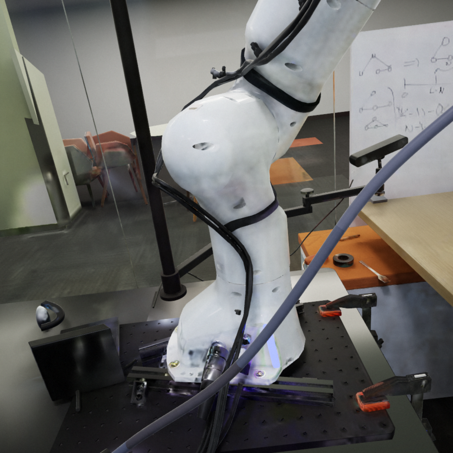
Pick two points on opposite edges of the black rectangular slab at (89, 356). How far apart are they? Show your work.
Actual span ≈ 13.7 cm
Edge pixels: (39, 370), (119, 348)
Span in pixels = √((119 − 39)² + (370 − 348)²) = 83 px
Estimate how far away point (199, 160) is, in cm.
39.8
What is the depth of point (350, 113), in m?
1.277
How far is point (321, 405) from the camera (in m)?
0.535
